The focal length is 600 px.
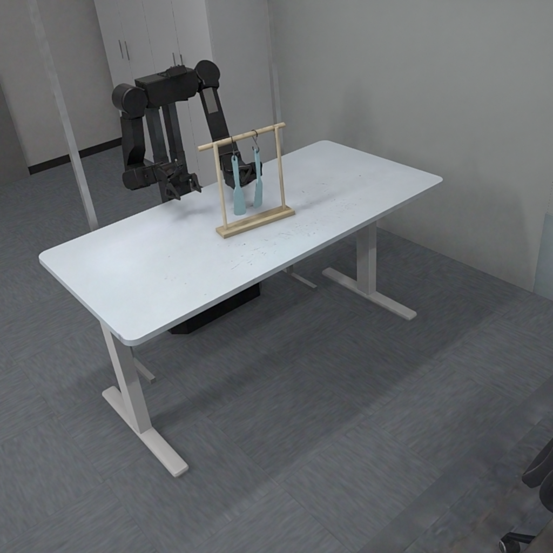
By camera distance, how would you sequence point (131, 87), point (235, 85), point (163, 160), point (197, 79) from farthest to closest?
1. point (235, 85)
2. point (163, 160)
3. point (197, 79)
4. point (131, 87)

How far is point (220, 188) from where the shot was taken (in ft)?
7.67

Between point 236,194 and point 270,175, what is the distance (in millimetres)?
532

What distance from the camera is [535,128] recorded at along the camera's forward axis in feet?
9.34

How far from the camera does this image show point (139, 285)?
217.5cm

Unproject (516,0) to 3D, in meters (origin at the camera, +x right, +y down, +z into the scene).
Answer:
(1.062, -1.223, 2.675)

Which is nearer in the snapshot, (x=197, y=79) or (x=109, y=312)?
(x=109, y=312)

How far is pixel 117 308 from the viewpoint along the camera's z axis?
2068 mm

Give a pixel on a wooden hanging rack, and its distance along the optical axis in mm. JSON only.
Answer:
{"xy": [270, 215], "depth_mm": 2515}

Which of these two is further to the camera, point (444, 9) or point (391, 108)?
point (391, 108)

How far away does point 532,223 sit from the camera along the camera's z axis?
307.1 centimetres

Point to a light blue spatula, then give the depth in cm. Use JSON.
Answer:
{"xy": [257, 186], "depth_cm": 244.5}

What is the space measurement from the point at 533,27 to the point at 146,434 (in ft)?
8.05

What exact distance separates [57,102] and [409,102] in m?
1.93

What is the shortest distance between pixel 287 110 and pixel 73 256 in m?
2.30

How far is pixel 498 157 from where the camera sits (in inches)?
120.84

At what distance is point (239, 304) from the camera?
10.831 feet

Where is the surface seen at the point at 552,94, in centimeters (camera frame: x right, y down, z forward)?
(124.6, -81.9, 272.0)

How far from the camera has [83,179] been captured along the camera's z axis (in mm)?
2488
